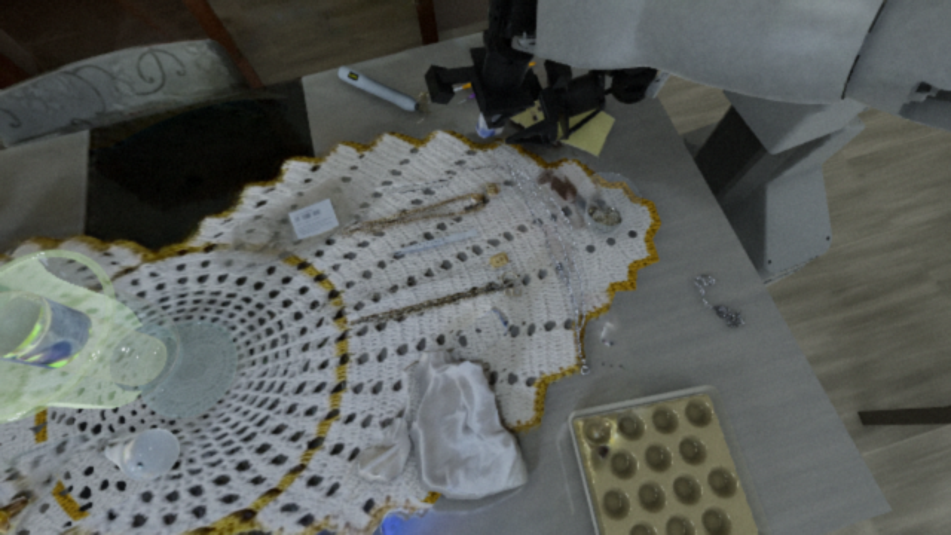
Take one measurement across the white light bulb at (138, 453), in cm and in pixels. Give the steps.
Actual size ≈ 6.0 cm
Opposite edges: (135, 434), (144, 479)
Size in pixels = √((144 − 135)² + (479 − 434)²) = 46 px
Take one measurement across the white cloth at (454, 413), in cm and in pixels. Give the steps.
Actual size ≈ 17.2 cm
Opposite edges: (438, 491), (465, 361)
Size in pixels = √((465 − 438)² + (491 − 361)²) = 133 px
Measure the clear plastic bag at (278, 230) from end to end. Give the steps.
Actual size ≈ 27.7 cm
Opposite edges: (217, 262), (368, 185)
Size in pixels = √((368 − 217)² + (262 − 185)²) = 169 px
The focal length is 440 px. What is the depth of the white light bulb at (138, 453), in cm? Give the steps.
Depth = focal length × actual size / size in pixels = 440 × 6.0 / 46 = 57.4 cm
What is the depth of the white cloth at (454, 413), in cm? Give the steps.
Depth = focal length × actual size / size in pixels = 440 × 17.2 / 133 = 56.9 cm
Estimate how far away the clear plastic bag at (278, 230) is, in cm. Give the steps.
Depth = focal length × actual size / size in pixels = 440 × 27.7 / 169 = 72.1 cm
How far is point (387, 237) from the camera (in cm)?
72.2
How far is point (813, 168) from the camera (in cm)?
112.2
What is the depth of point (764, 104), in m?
0.771
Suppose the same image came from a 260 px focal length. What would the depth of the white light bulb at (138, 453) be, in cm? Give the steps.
Depth = focal length × actual size / size in pixels = 260 × 6.0 / 46 = 33.9 cm
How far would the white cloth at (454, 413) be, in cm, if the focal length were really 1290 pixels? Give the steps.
Depth = focal length × actual size / size in pixels = 1290 × 17.2 / 133 = 166.8 cm
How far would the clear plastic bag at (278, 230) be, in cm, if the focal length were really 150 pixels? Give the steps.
Depth = focal length × actual size / size in pixels = 150 × 27.7 / 169 = 24.6 cm
